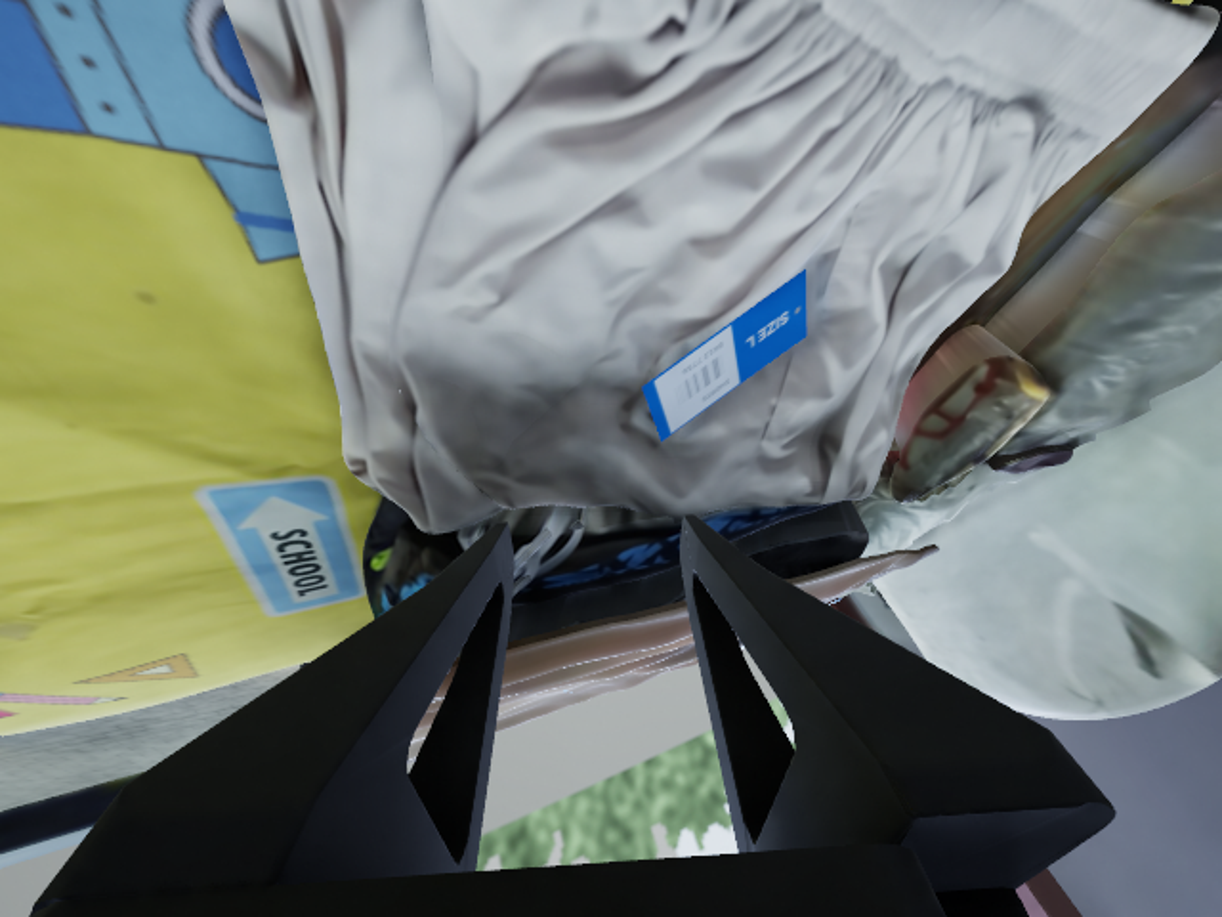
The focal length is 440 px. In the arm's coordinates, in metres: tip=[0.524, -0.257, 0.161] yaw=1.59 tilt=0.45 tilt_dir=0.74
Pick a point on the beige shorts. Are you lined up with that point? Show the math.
Beige shorts: at (377, 144)
Spot straight below the gripper: (509, 314)
Error right in the image: about -0.027 m
Error up in the image: about 0.063 m
Image right, in the arm's axes = (cos(yaw), sin(yaw)) = (cos(1.59), sin(1.59)) = (-0.019, 1.000)
Image up, in the arm's axes = (-sin(yaw), cos(yaw)) = (-1.000, -0.019)
Move = error right * image right + error up * image up = -0.027 * (-0.019, 1.000) + 0.063 * (-1.000, -0.019) = (-0.062, -0.028) m
Target = tip + move = (0.524, -0.257) + (-0.062, -0.028) = (0.462, -0.285) m
Length of the move = sqrt((-0.062)^2 + (-0.028)^2) = 0.068 m
Lined up (within 0.02 m)? 0.068 >= 0.02, so no
